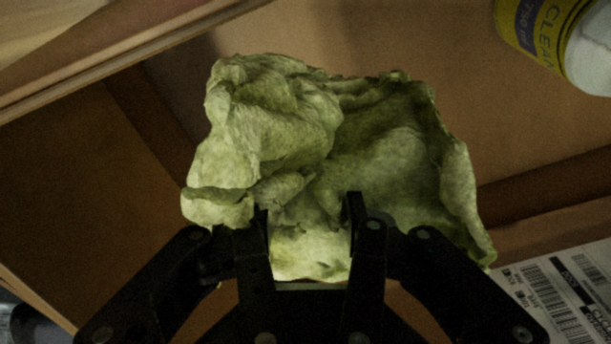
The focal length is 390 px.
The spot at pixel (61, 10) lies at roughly 14.2 inches from the camera.
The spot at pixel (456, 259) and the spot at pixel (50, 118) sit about 9.5 inches from each other.
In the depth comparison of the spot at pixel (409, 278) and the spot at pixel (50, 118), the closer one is the spot at pixel (409, 278).
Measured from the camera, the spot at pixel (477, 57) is 15.7 inches away.
